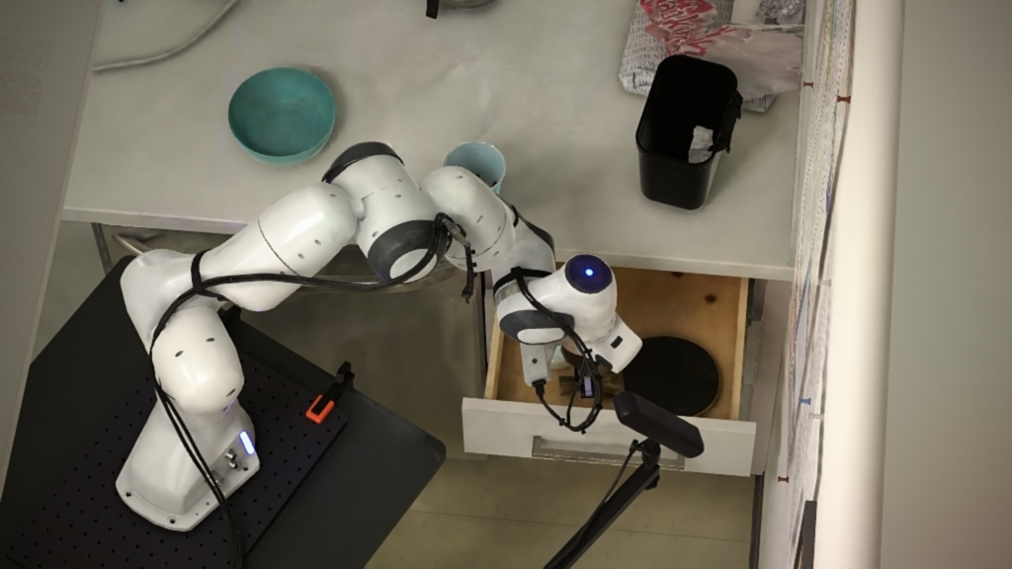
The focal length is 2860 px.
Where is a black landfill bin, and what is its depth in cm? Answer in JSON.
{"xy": [696, 87], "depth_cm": 447.1}
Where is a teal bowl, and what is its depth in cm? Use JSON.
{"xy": [295, 132], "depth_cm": 455.5}
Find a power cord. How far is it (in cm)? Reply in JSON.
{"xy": [107, 66], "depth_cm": 461.2}
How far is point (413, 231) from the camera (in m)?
3.853
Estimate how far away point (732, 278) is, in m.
4.604
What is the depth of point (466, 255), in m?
3.942
